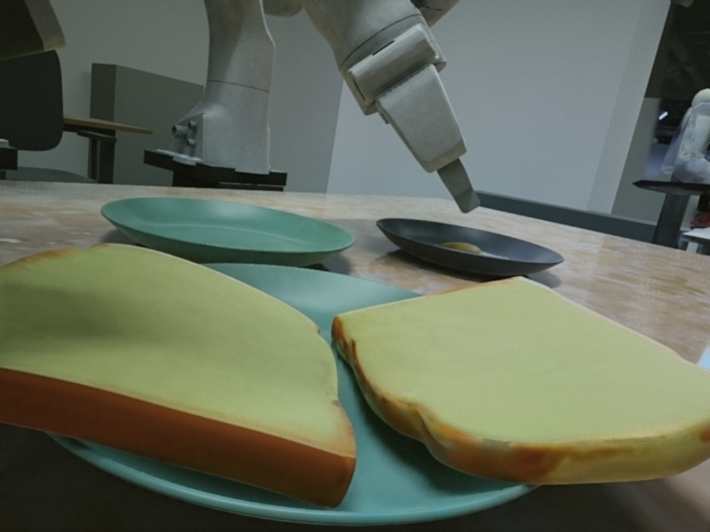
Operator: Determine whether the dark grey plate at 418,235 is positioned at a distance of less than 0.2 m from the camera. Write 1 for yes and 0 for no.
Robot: 0
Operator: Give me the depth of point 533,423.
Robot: 0.114 m.
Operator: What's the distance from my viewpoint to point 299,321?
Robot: 0.198 m.
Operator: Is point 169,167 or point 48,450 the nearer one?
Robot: Point 48,450.
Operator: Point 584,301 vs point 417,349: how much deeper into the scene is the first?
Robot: 0.223 m.
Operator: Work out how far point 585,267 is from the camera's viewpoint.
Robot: 0.561 m.
